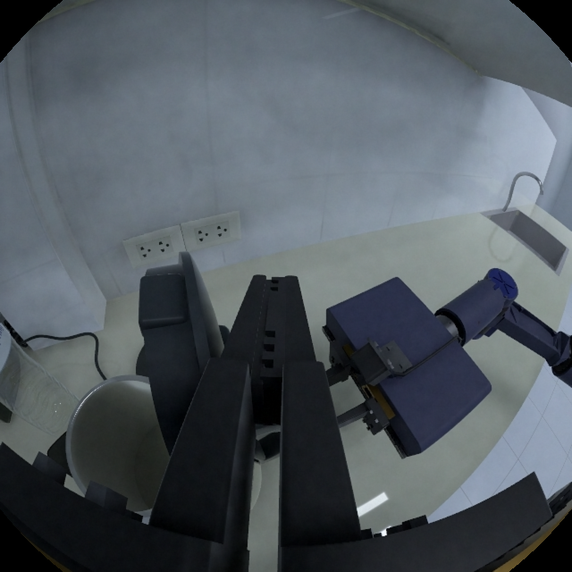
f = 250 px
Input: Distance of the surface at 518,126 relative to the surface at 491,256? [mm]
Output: Best guess: 828 mm.
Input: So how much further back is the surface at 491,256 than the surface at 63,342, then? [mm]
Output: Depth difference is 280 mm.
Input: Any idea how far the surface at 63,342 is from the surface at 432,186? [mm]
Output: Best guess: 1083 mm.
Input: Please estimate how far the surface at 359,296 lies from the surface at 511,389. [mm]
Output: My estimate is 426 mm.
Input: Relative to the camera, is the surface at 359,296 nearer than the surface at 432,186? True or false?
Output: true
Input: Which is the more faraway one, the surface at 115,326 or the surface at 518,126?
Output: The surface at 518,126 is further.
